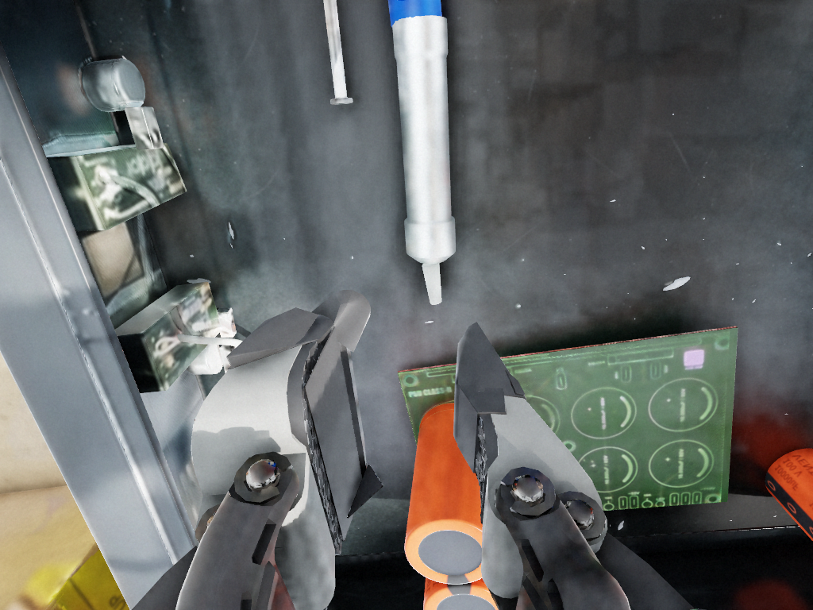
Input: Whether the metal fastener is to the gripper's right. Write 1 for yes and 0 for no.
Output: 0
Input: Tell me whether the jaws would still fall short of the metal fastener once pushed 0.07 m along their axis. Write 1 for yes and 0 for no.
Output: 1
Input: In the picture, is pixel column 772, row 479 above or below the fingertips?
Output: Below.
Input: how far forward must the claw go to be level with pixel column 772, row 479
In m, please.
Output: Approximately 0.046 m.
